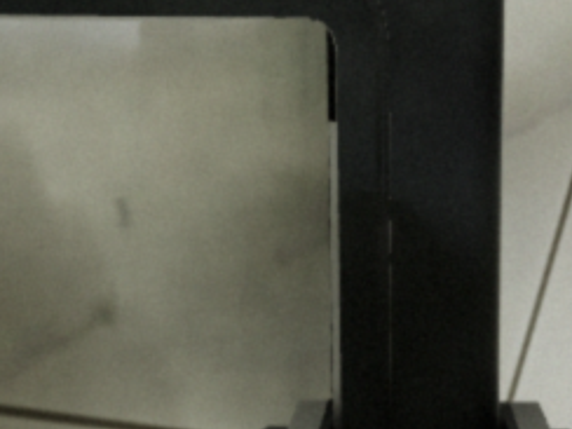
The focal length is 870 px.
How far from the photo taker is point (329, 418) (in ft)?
0.47

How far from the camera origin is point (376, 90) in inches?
5.06

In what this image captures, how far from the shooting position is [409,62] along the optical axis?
12.9cm

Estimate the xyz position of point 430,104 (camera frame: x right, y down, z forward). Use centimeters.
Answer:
(2.2, -1.7, 13.0)

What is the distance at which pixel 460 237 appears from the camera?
0.13m

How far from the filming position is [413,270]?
133 millimetres

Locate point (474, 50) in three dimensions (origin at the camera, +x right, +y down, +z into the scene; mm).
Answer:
(29, -25, 129)

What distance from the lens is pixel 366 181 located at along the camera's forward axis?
0.13m

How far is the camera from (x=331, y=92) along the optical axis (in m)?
0.19

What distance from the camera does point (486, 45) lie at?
13.0 centimetres

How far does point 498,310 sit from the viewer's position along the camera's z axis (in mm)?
138
